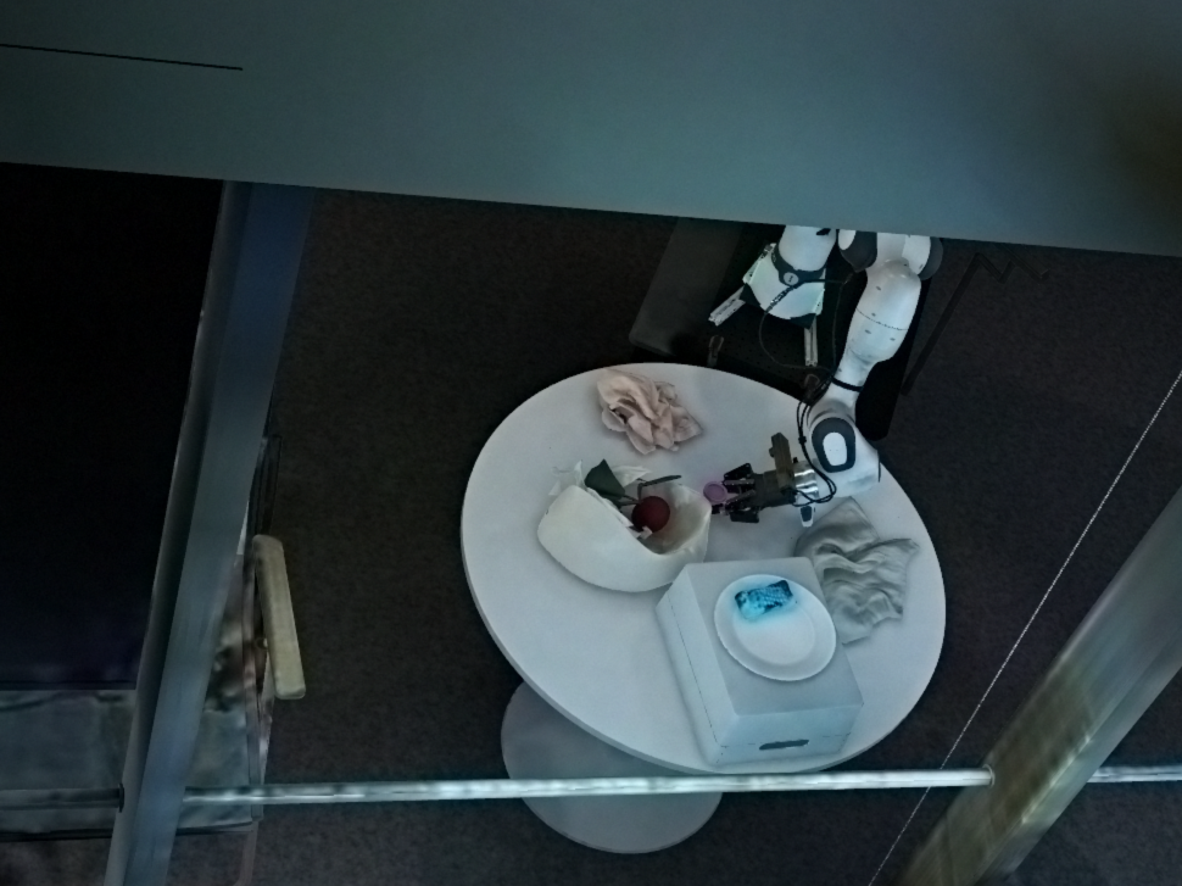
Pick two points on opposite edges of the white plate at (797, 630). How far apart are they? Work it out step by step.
Physical span ≈ 23.8 cm
Edges: (717, 598), (832, 655)
Span in pixels = √((832 − 717)² + (655 − 598)²) = 128 px
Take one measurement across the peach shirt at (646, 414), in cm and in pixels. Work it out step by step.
Physical span ≈ 19.6 cm
Edges: (616, 369), (668, 448)
Span in pixels = √((668 − 616)² + (448 − 369)²) = 95 px
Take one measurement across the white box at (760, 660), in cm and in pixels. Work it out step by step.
Physical span ≈ 38.9 cm
Edges: (728, 560), (792, 757)
Span in pixels = √((792 − 728)² + (757 − 560)²) = 207 px
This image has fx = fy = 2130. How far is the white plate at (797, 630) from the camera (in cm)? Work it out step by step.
Distance = focal length × physical span ÷ span in pixels = 2130 × 23.8 ÷ 128 = 396.0 cm
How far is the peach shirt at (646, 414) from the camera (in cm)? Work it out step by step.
Distance = focal length × physical span ÷ span in pixels = 2130 × 19.6 ÷ 95 = 439.5 cm
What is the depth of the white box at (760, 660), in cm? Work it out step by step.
Distance = focal length × physical span ÷ span in pixels = 2130 × 38.9 ÷ 207 = 400.3 cm
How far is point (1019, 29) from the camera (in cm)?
278.8
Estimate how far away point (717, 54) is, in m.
2.56
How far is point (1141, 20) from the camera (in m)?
2.89
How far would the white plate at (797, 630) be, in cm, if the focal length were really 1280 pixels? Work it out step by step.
Distance = focal length × physical span ÷ span in pixels = 1280 × 23.8 ÷ 128 = 238.0 cm
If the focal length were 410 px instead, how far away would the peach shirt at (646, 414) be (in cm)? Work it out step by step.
Distance = focal length × physical span ÷ span in pixels = 410 × 19.6 ÷ 95 = 84.6 cm
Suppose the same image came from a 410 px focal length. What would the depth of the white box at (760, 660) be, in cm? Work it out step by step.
Distance = focal length × physical span ÷ span in pixels = 410 × 38.9 ÷ 207 = 77.0 cm
